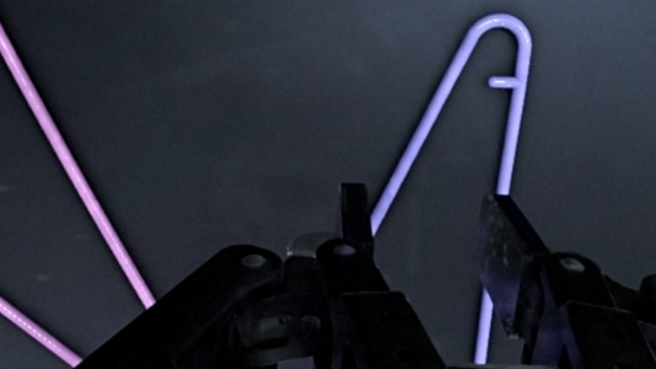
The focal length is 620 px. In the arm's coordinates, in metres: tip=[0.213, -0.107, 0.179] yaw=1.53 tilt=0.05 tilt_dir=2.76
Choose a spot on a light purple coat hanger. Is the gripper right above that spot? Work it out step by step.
Light purple coat hanger: pixel (499, 19)
Spot straight below the gripper: (364, 87)
Error right in the image ≈ 0.070 m
Error up in the image ≈ 0.044 m
Image right, in the arm's axes = (cos(yaw), sin(yaw)) = (cos(1.53), sin(1.53)) = (0.041, 0.999)
Image up, in the arm's axes = (-sin(yaw), cos(yaw)) = (-0.999, 0.041)
Move = error right × image right + error up × image up = 0.070 × (0.041, 0.999) + 0.044 × (-0.999, 0.041) = (-0.041, 0.072) m
New position = tip + move = (0.213, -0.107) + (-0.041, 0.072) = (0.172, -0.035) m
Distance to move = √((-0.041)² + 0.072²) = 0.083 m
Lined up (within 0.02 m)? 0.083 ≥ 0.02, so no
